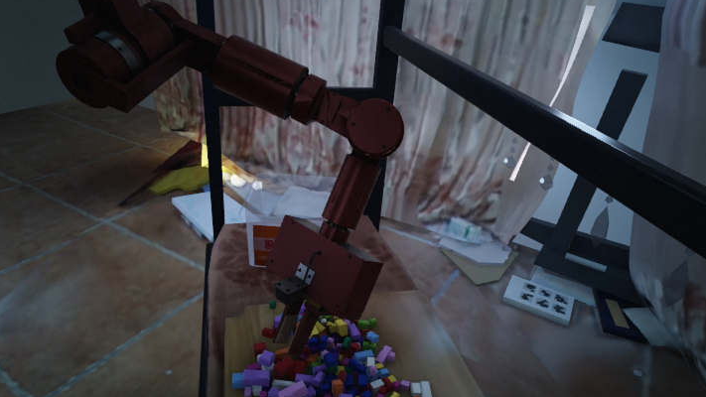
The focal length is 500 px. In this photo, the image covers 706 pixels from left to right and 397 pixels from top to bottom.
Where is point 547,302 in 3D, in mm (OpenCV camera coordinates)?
(608, 324, 1565)

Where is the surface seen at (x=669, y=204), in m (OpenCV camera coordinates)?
(0.200, 0.004, 0.317)

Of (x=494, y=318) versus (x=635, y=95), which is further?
(x=494, y=318)

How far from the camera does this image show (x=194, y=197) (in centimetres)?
204.2

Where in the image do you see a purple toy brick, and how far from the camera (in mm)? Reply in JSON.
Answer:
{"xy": [250, 379], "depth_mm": 617}

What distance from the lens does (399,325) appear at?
75.2cm

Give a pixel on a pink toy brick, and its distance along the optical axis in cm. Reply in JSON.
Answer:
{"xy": [290, 395], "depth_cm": 58.9}

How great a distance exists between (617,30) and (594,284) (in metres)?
0.777

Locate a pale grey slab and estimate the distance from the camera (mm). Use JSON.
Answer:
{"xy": [490, 256], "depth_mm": 1778}

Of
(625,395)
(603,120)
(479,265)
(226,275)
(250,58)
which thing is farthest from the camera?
(479,265)

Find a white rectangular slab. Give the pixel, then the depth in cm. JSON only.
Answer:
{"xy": [526, 294], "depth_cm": 159.6}

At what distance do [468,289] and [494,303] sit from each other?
0.097m

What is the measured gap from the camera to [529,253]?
6.083ft

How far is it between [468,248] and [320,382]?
1287 mm

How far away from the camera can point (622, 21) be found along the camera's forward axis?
1368mm

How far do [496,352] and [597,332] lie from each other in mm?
337

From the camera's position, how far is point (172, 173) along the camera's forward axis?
2.273m

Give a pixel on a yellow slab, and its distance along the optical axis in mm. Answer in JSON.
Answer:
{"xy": [182, 181], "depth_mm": 2196}

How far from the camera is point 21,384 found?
3.970ft

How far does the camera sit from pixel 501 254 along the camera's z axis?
1.794 metres

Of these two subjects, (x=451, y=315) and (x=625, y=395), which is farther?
(x=451, y=315)

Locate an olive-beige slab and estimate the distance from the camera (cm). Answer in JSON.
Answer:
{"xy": [467, 267], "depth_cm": 173.2}

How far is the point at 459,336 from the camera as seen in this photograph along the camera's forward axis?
143.8 cm
